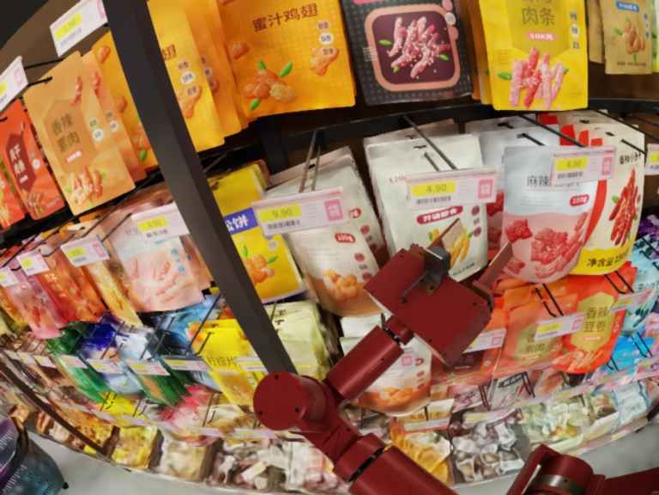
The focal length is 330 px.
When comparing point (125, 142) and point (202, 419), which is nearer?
point (125, 142)

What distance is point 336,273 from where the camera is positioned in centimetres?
55.7

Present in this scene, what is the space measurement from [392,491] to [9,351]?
128.3 centimetres

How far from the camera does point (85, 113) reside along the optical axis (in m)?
0.39

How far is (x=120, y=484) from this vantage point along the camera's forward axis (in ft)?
3.69

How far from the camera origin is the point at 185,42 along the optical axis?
0.33 meters

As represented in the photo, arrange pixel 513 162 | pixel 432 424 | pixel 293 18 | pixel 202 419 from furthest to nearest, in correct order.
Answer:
1. pixel 202 419
2. pixel 432 424
3. pixel 513 162
4. pixel 293 18

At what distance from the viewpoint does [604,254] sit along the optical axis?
45.9 centimetres

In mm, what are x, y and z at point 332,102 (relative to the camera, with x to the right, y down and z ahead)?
(4, -195, 415)

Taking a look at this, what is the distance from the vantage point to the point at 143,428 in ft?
3.91

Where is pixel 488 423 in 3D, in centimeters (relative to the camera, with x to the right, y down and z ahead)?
(55.2, 60.9, 93.9)

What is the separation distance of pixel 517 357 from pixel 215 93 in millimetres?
744

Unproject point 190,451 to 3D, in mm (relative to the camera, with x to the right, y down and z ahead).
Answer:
(-575, 840, 1094)

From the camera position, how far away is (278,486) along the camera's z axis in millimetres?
926

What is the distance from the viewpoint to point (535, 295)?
0.57m

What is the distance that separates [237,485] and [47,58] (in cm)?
142.9

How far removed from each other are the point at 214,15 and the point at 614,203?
2.420ft

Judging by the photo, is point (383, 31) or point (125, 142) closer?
point (383, 31)

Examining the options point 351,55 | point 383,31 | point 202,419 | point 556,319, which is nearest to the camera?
point 383,31

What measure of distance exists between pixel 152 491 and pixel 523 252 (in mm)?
1740

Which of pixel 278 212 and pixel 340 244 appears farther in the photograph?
pixel 340 244

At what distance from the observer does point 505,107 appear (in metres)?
0.36

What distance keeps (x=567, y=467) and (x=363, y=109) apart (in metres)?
0.63
